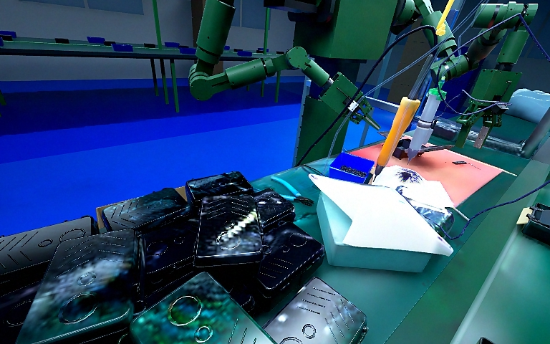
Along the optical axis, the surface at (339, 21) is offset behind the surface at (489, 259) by 25.5 centimeters.
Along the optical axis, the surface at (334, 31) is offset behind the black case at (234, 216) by 38.3 centimeters.
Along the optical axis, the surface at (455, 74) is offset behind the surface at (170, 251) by 57.4 centimeters.
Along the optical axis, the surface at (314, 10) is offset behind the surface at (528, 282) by 27.3 centimeters.
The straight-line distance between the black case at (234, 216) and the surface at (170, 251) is 10.1 centimeters.
